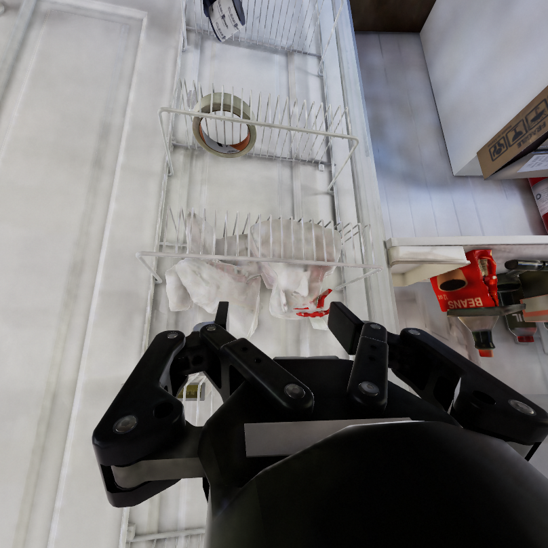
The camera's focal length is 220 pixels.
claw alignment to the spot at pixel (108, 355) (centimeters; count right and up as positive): (-21.6, -12.0)
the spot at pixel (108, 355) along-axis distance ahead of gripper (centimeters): 11.8
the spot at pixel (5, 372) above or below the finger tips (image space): below
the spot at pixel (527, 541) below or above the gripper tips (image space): below
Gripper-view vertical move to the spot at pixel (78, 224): up
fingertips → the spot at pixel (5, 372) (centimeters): 37.6
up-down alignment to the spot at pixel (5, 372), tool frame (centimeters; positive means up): -12.9
